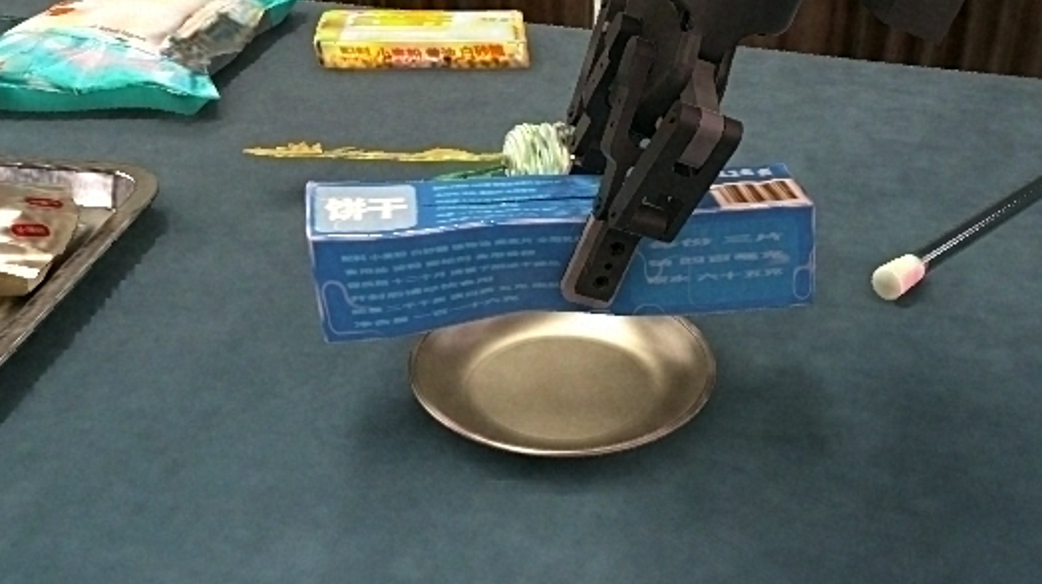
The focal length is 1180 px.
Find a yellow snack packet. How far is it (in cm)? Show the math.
Position in the image: (404, 32)
Endpoints: (314, 39), (524, 39)
Apparent span = 524 - 314 = 210 px
Real span ≈ 14.8 cm
Distance from the camera = focal length · real span / apparent span = 1180 · 14.8 / 210 = 83.2 cm
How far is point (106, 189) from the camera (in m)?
0.651
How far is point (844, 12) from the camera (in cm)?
101.9
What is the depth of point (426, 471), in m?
0.483
